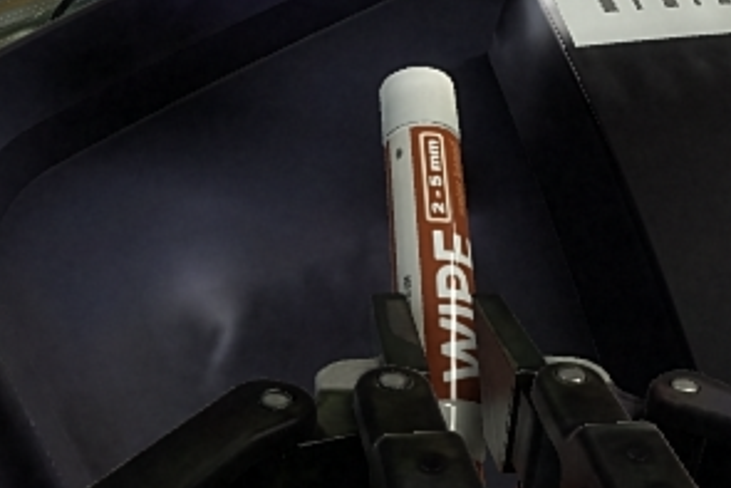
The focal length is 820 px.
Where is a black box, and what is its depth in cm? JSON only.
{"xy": [675, 117], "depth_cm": 21.6}
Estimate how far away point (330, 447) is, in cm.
11.9
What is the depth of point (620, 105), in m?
0.22
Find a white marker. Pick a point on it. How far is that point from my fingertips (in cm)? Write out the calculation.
Where the fingertips would meet: pixel (432, 337), depth ≈ 17.3 cm
White marker: pixel (434, 256), depth ≈ 16.7 cm
Ahead = object depth - fingertip depth = 16.7 - 17.3 = -0.6 cm
Right of the fingertips ≈ 0.0 cm
Down from the fingertips ≈ -1.7 cm
Distance = sqrt(ahead^2 + right^2 + down^2) = sqrt((-0.6)^2 + 0.0^2 + (-1.7)^2) = 1.8 cm
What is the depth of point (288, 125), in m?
0.28
